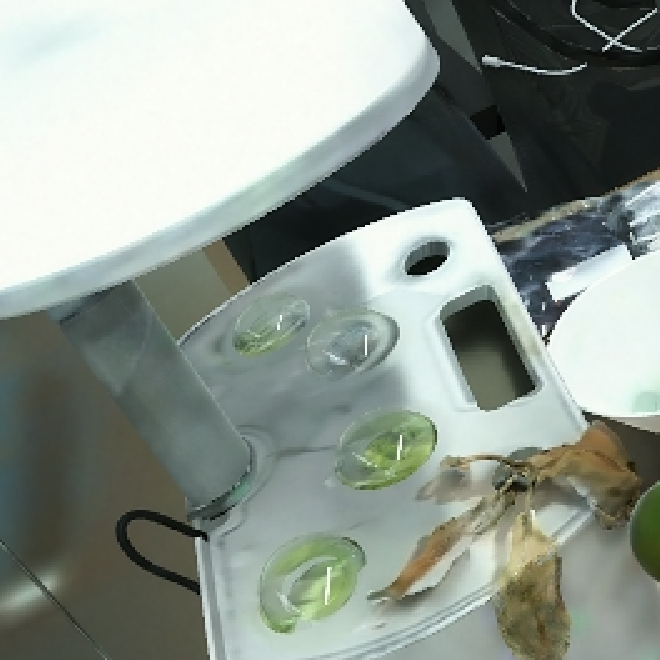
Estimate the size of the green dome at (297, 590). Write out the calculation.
Actual size ≈ 4.1 cm
Edge pixels: (265, 623), (349, 539)
Apparent size = √((349 - 265)² + (623 - 539)²) = 119 px
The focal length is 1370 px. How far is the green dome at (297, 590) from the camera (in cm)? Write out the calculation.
Distance from the camera = focal length · actual size / apparent size = 1370 · 4.1 / 119 = 47.2 cm
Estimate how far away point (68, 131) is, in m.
0.40
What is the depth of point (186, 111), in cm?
37.8
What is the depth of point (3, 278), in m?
0.35
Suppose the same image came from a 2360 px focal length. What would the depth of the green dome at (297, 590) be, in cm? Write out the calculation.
Distance from the camera = focal length · actual size / apparent size = 2360 · 4.1 / 119 = 81.3 cm
